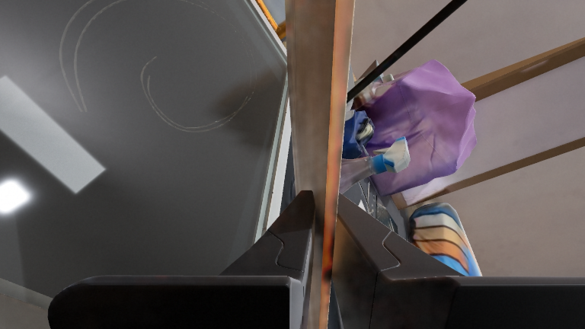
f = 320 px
> For point (349, 141) and point (410, 171), whose distance to the camera is larger?
point (410, 171)
> Which one is closer up, point (567, 19) or point (381, 321)?
point (381, 321)
> Along the viewing direction, how far away is point (218, 327)? Answer in centimetres. Leave out the unit.
3.9
